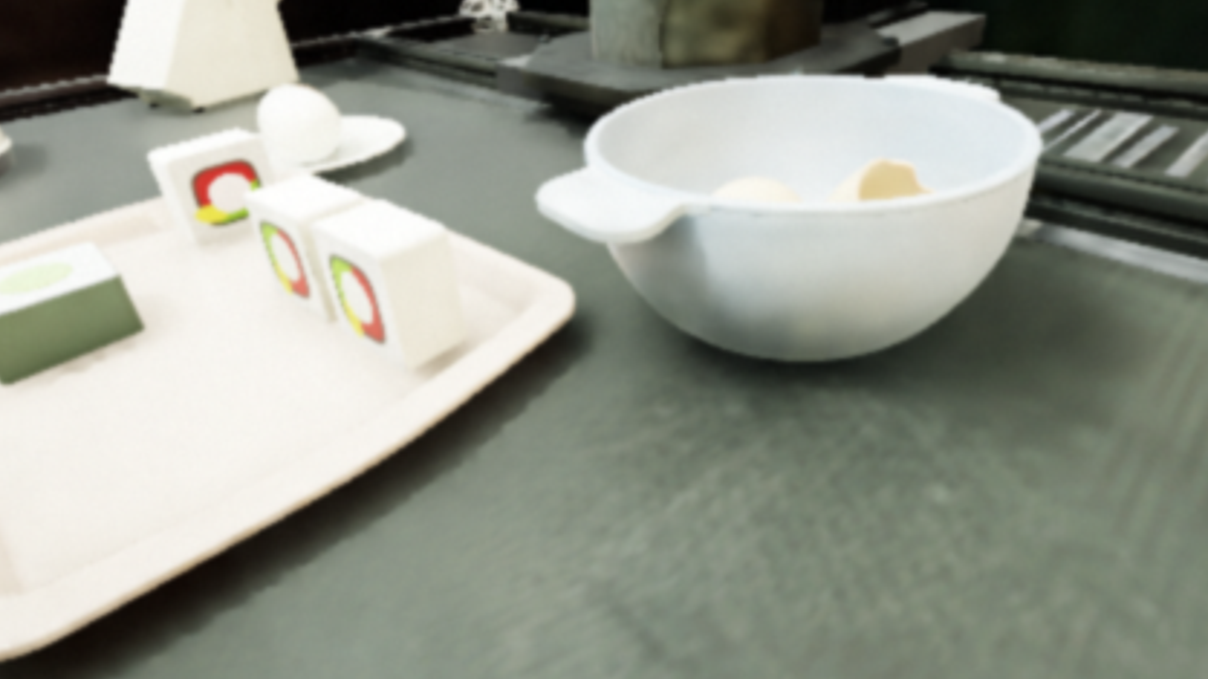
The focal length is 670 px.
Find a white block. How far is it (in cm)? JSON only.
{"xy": [400, 275], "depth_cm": 17.1}
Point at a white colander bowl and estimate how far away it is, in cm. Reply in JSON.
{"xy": [721, 264], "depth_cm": 15.0}
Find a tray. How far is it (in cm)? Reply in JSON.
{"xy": [18, 475], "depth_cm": 15.8}
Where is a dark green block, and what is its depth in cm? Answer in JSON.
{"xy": [65, 322], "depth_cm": 19.5}
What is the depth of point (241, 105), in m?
0.51
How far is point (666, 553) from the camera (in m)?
0.13
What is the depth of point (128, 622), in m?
0.12
